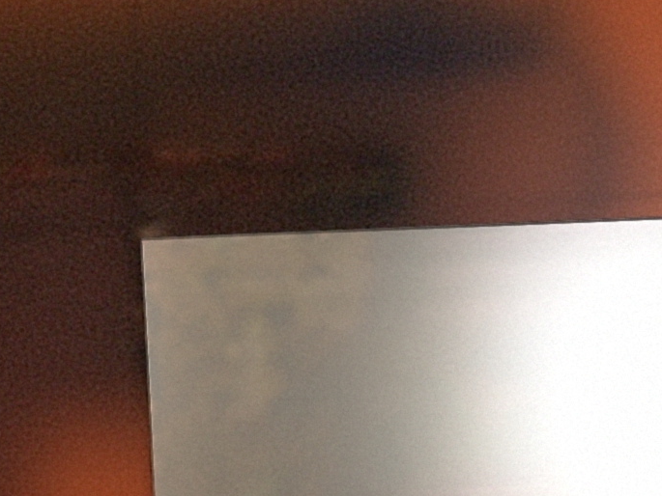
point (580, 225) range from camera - 0.585m
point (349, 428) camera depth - 0.581m
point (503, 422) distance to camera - 0.580m
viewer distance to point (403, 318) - 0.583m
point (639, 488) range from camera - 0.578m
